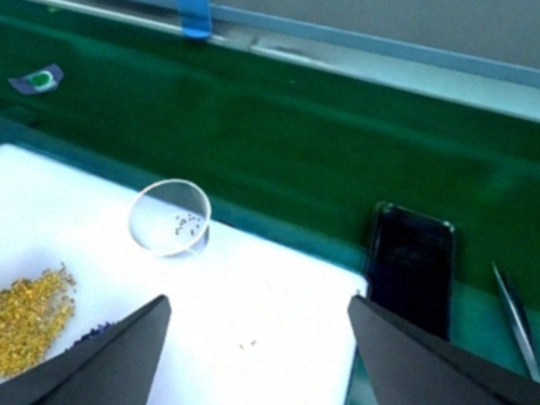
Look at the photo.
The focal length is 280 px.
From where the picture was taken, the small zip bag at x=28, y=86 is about 15.9 inches away.
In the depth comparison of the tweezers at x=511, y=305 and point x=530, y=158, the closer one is the tweezers at x=511, y=305.
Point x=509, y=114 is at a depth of 16.9 inches.
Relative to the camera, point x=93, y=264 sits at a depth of 10.4 inches.
